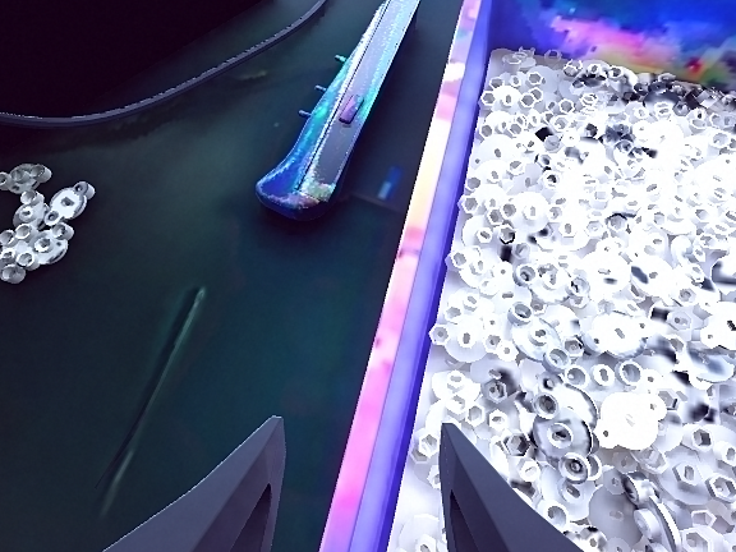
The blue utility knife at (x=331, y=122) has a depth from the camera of 20.5 centimeters.
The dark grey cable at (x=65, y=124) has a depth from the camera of 16.4 centimeters.
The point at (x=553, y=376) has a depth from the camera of 15.2 centimeters.
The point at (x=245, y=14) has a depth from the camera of 24.9 centimeters.
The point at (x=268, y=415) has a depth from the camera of 18.4 centimeters.
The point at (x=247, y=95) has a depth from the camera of 23.1 centimeters.
